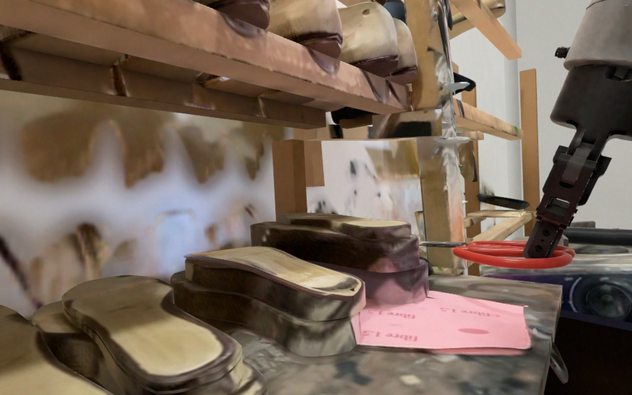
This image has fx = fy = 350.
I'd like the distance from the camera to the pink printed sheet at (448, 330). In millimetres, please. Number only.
279
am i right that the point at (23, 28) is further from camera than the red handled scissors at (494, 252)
nope
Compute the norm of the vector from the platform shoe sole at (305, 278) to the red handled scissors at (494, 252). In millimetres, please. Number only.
199
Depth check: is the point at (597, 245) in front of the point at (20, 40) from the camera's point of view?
nope
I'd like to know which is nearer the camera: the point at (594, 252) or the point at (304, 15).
point at (304, 15)
